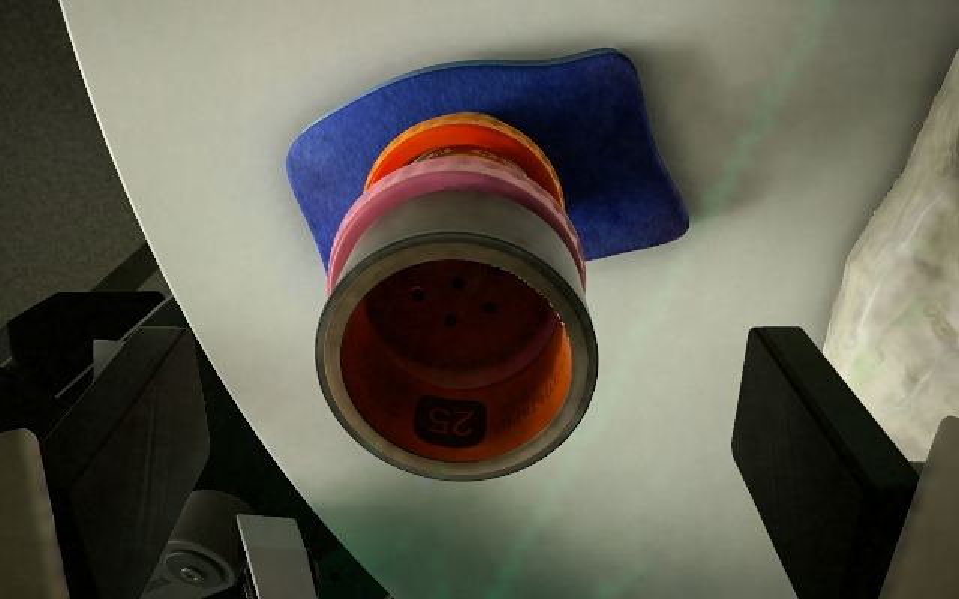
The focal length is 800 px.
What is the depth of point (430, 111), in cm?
23.6
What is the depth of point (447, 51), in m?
0.24
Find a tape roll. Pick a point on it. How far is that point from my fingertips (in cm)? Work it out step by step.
Where the fingertips would meet: pixel (471, 358), depth ≈ 12.5 cm
Tape roll: pixel (504, 427), depth ≈ 14.5 cm
Forward = object depth − fingertip depth = 14.5 − 12.5 = 2.0 cm
Right of the fingertips ≈ 0.6 cm
Down from the fingertips ≈ 1.4 cm
Straight-line distance = √(forward² + right² + down²) = √(2.0² + 0.6² + 1.4²) = 2.5 cm
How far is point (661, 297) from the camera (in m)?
0.28
